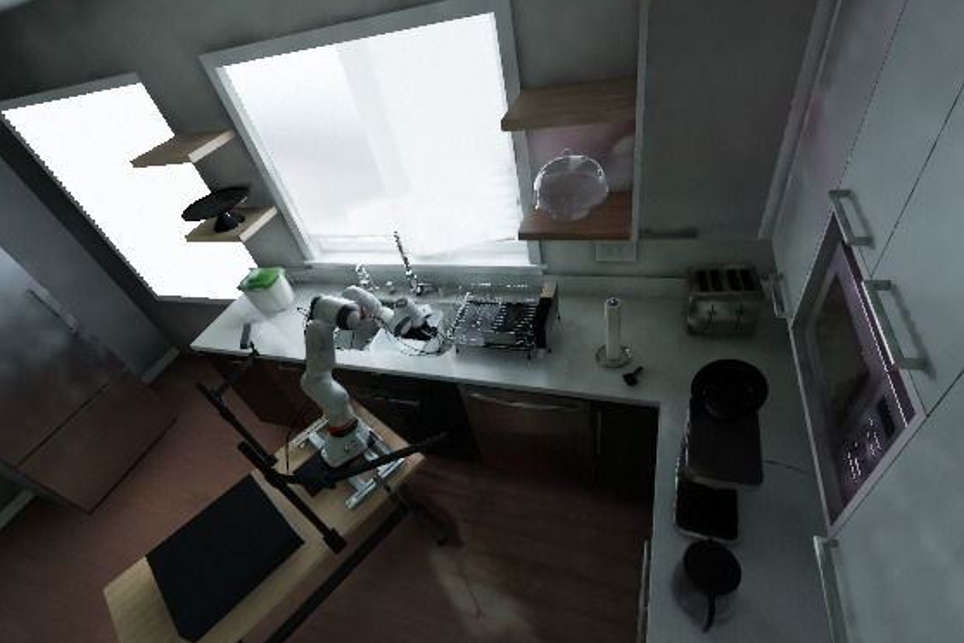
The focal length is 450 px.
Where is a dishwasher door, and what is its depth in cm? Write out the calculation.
Location: (541, 438)
Edges: (471, 428), (592, 443)
Apparent span = √((592 − 471)² + (443 − 428)²) = 122 px
Actual span ≈ 59.4 cm
Distance = focal length × actual span / apparent span = 450 × 59.4 / 122 = 219.1 cm
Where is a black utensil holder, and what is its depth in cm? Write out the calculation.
Location: (545, 311)
Edges: (538, 349), (555, 283)
Apparent span = √((555 − 538)² + (349 − 283)²) = 68 px
Actual span ≈ 31.2 cm
Distance = focal length × actual span / apparent span = 450 × 31.2 / 68 = 206.5 cm
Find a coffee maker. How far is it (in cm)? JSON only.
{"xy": [716, 445], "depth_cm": 118.1}
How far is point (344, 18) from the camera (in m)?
1.71
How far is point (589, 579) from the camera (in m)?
2.16
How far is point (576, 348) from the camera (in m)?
2.00
